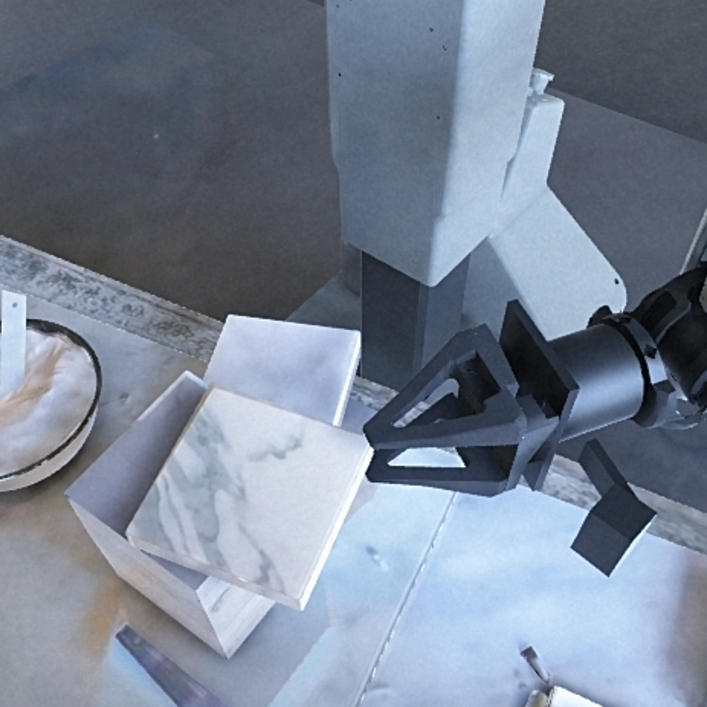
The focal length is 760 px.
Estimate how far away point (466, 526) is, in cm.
53.0
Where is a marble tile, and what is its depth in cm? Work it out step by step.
Location: (274, 484)
Edge pixels: (166, 459), (340, 526)
Size in the image = sqrt((340 - 166)^2 + (526 - 459)^2) = 186 px
Real size: about 10.3 cm
Depth = focal length * real size / size in the image = 760 * 10.3 / 186 = 42.1 cm
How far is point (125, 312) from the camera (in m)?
0.67
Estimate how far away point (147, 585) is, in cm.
47.0
